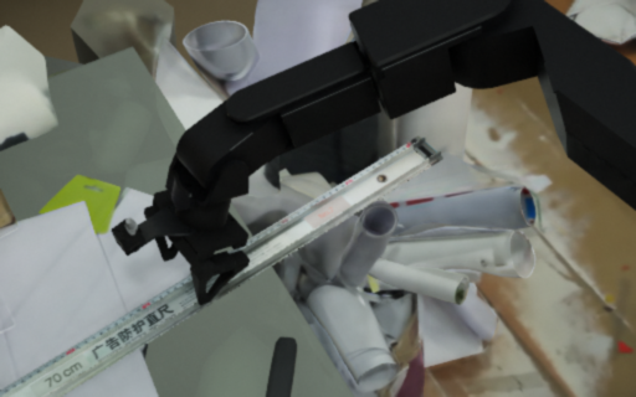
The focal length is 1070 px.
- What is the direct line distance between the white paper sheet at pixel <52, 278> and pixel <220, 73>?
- 0.6 meters
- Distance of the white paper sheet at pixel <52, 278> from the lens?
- 1.3 meters
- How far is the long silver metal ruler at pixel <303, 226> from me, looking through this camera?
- 1.3 meters
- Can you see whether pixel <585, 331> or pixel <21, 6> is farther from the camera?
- Pixel <21, 6>
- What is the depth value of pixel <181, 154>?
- 1.1 meters
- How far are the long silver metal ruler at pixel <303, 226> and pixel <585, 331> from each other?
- 1.0 meters
